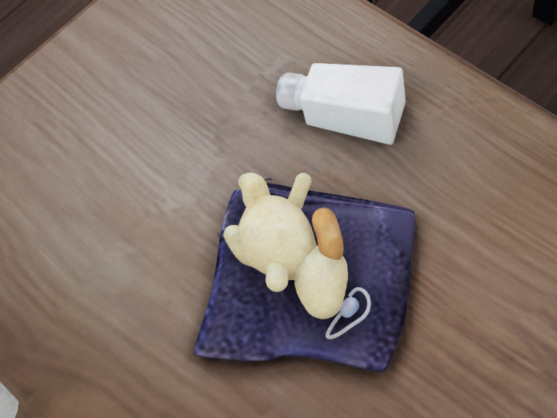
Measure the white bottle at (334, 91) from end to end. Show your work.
Actual span ≈ 7.6 cm
Endpoints: (279, 78), (403, 108)
Apparent span = √((403 − 279)² + (108 − 78)²) = 128 px
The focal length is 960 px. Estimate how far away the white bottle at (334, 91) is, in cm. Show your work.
Distance = focal length × actual span / apparent span = 960 × 7.6 / 128 = 57.0 cm
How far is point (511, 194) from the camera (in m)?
0.55
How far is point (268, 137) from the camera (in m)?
0.59
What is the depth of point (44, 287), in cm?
55.2
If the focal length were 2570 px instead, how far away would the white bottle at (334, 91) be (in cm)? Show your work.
Distance = focal length × actual span / apparent span = 2570 × 7.6 / 128 = 152.6 cm
